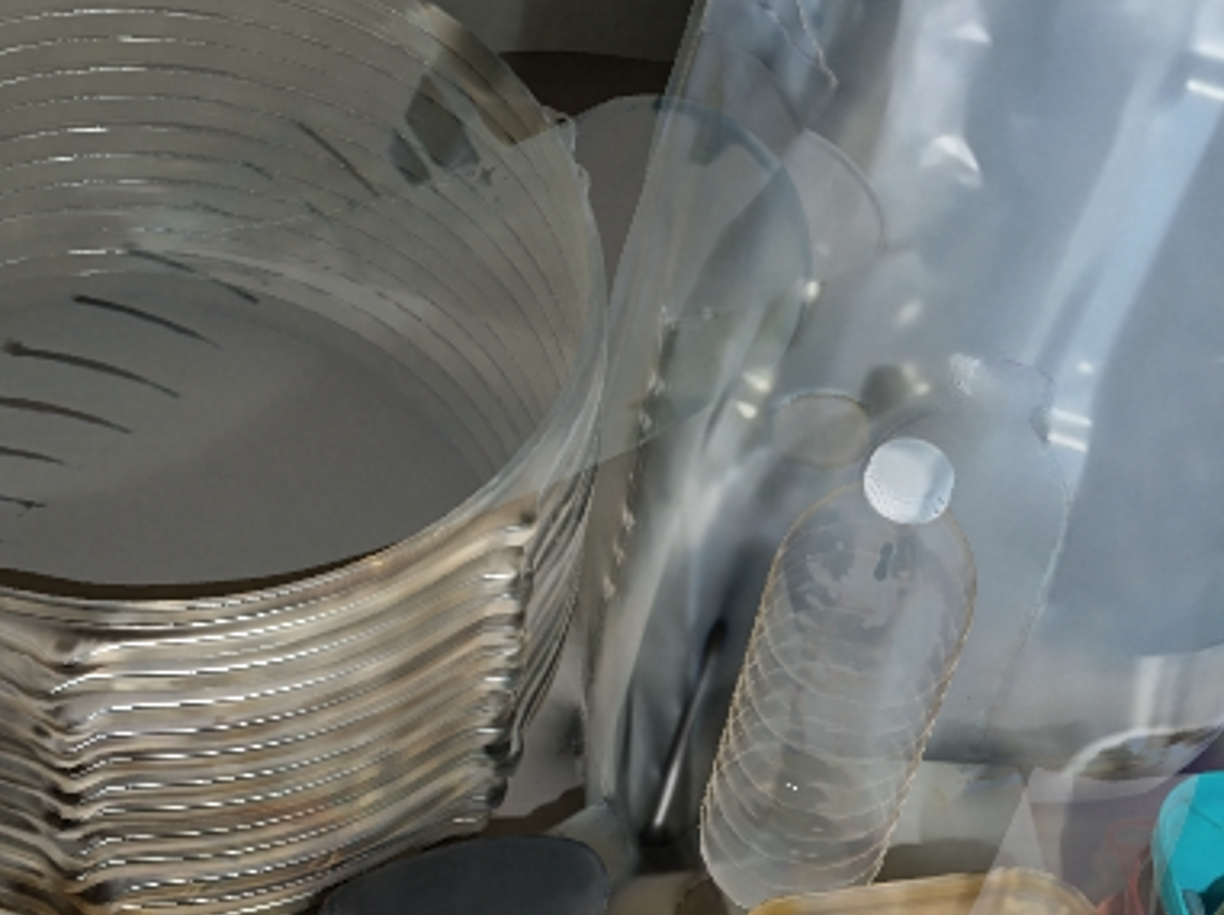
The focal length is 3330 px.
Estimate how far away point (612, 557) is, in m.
1.449
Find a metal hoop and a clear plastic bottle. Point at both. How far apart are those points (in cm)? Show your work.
Metal hoop: pixel (313, 736), depth ≈ 124.9 cm
Clear plastic bottle: pixel (840, 743), depth ≈ 126.0 cm
Difference in the image plane ≈ 19.8 cm
Depth difference = 126.0 - 124.9 = 1.1 cm
Total distance = √(difference in the image plane² + depth difference²) = √(19.8² + 1.1²) = 19.8 cm
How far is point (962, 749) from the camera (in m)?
1.437
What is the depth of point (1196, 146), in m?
1.185
